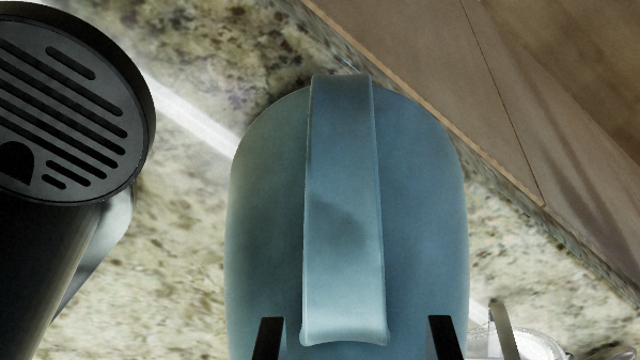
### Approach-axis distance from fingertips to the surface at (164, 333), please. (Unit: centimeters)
22.0 cm

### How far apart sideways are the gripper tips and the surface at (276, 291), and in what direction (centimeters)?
3.0 cm to the left

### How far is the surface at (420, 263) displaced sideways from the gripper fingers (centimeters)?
2.7 cm to the right

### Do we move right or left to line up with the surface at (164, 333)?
Left

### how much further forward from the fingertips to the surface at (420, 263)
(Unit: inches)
2.2 in

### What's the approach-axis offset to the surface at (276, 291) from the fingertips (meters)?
0.043 m

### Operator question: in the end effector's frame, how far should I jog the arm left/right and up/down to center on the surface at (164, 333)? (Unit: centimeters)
13.7 cm to the left and 14.7 cm down

